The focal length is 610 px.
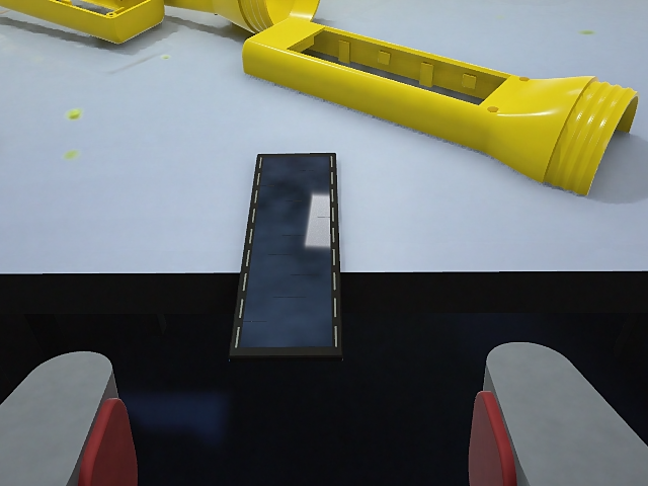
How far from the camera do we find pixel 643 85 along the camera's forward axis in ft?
0.884

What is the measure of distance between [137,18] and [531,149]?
21.2cm

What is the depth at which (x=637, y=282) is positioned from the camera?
18.5 cm

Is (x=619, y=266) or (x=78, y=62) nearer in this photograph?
(x=619, y=266)

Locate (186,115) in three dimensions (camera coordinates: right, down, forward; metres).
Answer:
(-0.058, -0.054, 0.256)

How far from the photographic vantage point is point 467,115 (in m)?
0.227

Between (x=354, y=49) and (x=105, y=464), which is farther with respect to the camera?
(x=354, y=49)

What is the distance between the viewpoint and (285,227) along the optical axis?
0.195m

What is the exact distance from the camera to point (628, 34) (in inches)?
12.22

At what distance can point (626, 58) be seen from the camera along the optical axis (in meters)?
0.290

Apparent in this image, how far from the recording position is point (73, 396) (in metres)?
0.131

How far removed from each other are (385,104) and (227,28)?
0.126m

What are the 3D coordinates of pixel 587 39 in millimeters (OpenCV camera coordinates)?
(131, -101, 307)

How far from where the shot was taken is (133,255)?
0.623ft

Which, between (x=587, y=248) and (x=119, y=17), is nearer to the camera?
(x=587, y=248)

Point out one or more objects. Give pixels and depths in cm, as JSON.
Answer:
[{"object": "yellow casing", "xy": [545, 140], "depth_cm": 21.0}, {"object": "black solar panel", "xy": [292, 271], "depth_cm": 17.9}]

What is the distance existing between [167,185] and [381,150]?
8.1 cm

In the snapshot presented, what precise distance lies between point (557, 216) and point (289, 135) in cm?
10.5
